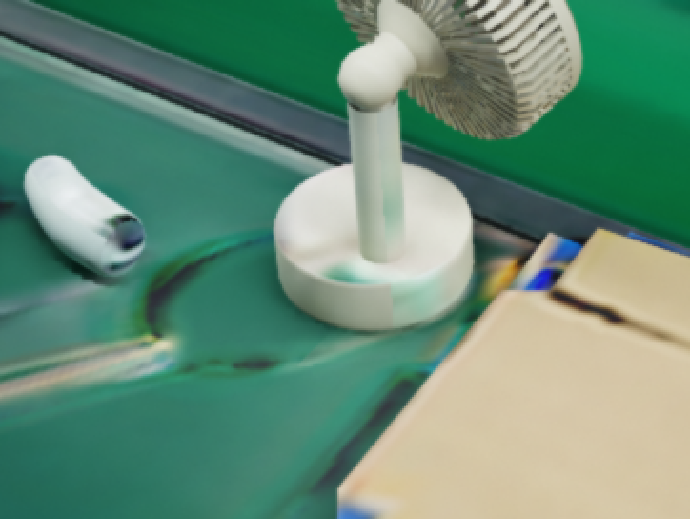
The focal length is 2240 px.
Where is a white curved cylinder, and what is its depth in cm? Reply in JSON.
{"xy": [103, 226], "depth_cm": 123.1}
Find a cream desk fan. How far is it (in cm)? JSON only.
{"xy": [376, 271], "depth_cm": 119.3}
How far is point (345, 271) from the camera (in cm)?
119.4
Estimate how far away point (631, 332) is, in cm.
115.8
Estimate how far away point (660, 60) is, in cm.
138.9
